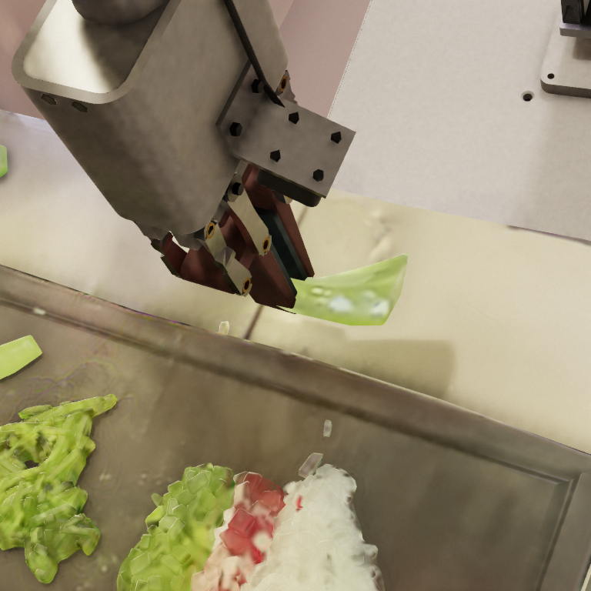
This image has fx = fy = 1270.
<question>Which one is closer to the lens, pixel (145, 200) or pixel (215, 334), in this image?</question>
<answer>pixel (145, 200)</answer>
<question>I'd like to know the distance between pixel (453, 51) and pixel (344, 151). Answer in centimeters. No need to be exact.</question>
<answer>roughly 83cm</answer>
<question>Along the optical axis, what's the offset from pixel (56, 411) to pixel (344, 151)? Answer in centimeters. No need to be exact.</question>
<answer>roughly -13cm</answer>
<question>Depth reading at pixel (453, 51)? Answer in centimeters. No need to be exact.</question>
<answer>roughly 123cm</answer>
